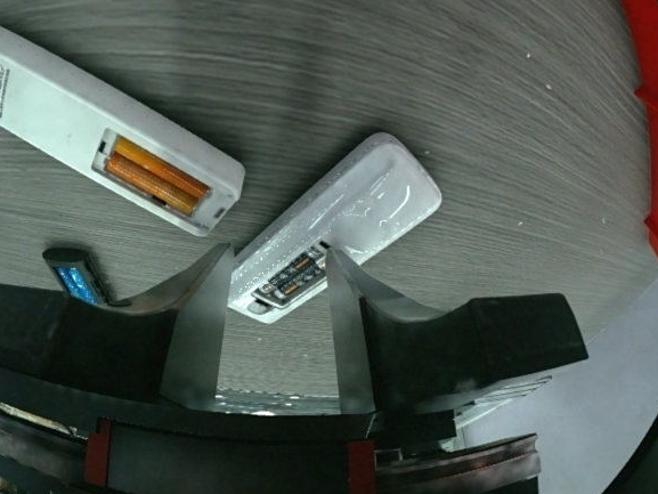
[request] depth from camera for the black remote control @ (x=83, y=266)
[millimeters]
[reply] 160 mm
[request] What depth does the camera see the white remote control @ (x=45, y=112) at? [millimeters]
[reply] 85 mm
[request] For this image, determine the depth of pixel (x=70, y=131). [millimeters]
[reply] 93 mm
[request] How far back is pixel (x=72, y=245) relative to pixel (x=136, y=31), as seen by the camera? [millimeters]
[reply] 72 mm
